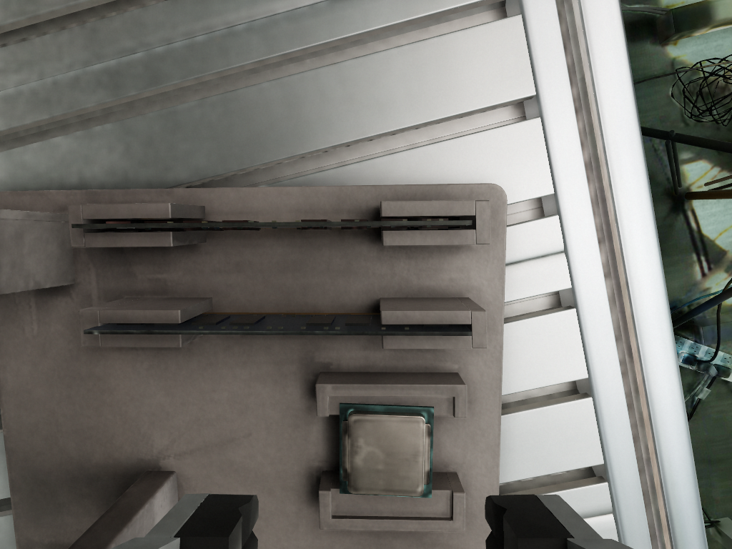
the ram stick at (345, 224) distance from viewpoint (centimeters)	12
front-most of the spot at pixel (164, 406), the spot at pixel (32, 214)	spot at pixel (32, 214)
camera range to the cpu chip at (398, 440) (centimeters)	14
